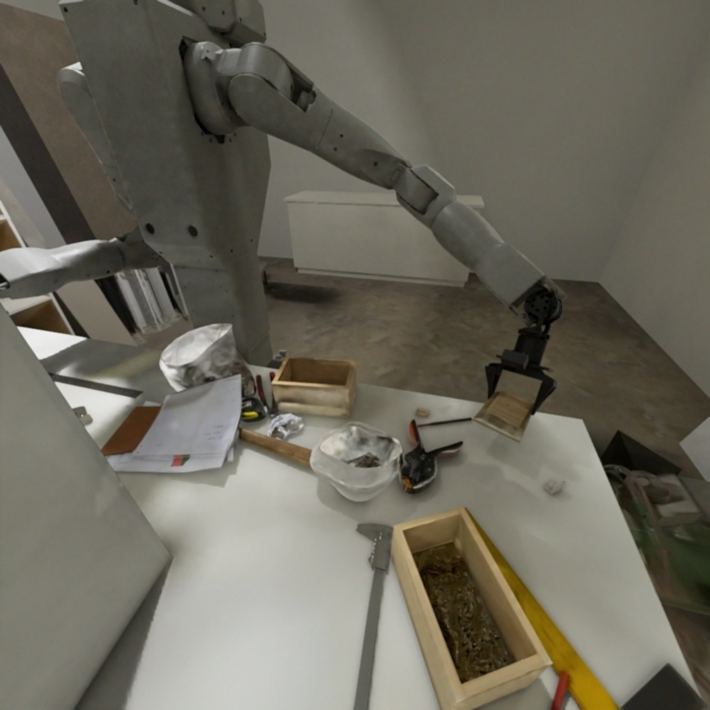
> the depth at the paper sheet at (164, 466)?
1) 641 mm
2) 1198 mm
1) 641 mm
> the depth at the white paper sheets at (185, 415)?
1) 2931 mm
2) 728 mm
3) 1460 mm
2) 728 mm
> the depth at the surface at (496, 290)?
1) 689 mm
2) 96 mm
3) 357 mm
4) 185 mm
1) 689 mm
